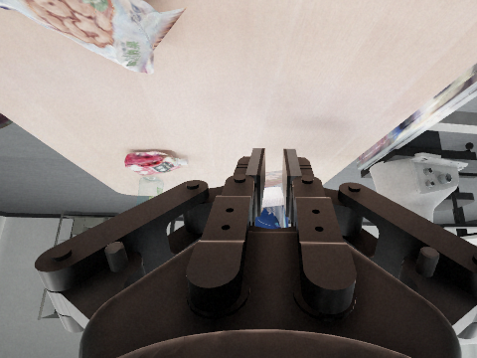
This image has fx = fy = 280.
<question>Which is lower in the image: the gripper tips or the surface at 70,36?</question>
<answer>the gripper tips</answer>
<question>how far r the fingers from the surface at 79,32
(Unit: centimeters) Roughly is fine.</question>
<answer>25</answer>
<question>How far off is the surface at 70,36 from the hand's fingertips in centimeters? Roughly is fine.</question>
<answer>26</answer>
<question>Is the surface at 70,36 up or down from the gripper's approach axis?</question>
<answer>up</answer>
